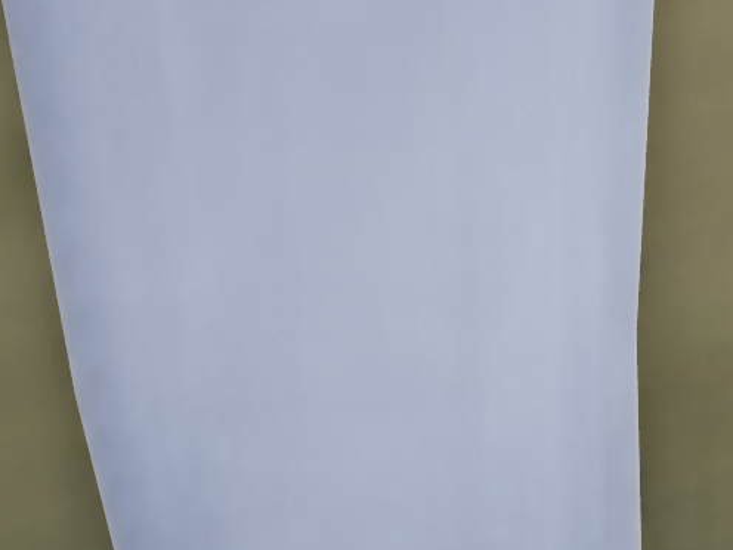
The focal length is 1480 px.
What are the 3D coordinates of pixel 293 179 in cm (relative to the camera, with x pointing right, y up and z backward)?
(-0.4, 0.5, -8.4)

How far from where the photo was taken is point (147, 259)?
0.086m

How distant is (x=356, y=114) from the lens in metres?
0.082

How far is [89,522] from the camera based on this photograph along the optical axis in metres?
0.144

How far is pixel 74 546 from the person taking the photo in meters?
0.145

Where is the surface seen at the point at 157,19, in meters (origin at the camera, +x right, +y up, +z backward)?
(-0.011, 0.014, -0.081)

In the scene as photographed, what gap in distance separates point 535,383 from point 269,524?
19 millimetres

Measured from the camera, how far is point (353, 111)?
3.23 inches

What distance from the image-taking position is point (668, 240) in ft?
0.430

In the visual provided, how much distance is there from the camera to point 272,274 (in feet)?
0.282

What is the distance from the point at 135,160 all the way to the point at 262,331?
1.2cm

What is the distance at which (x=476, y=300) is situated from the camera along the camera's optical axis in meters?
0.087

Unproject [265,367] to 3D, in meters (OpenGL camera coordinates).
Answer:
(-0.006, -0.006, -0.089)

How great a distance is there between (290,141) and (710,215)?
59 mm

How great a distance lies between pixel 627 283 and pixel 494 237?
10 mm

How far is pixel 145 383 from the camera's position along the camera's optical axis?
90mm
